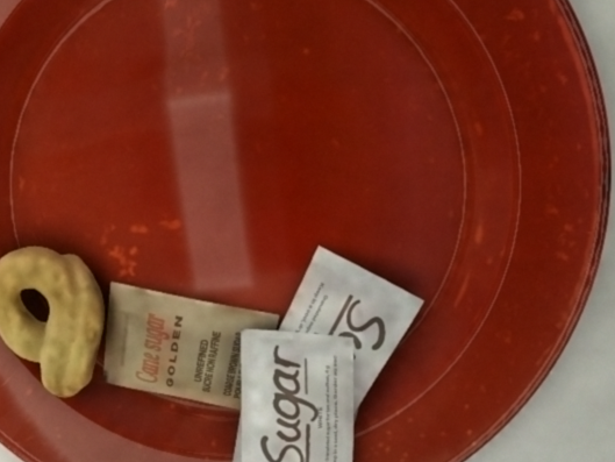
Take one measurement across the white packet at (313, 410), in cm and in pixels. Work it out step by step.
Physical size: about 4.0 cm
Edges: (242, 410), (353, 410)
Size in the image = 353 - 242 = 111 px
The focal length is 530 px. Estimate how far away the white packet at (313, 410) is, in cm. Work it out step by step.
Depth = focal length * physical size / size in the image = 530 * 4.0 / 111 = 19.1 cm
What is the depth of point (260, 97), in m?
0.164
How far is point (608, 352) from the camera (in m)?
0.199
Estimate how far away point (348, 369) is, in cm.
18.1
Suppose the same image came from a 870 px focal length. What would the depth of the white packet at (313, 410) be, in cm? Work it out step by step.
Depth = focal length * physical size / size in the image = 870 * 4.0 / 111 = 31.4 cm
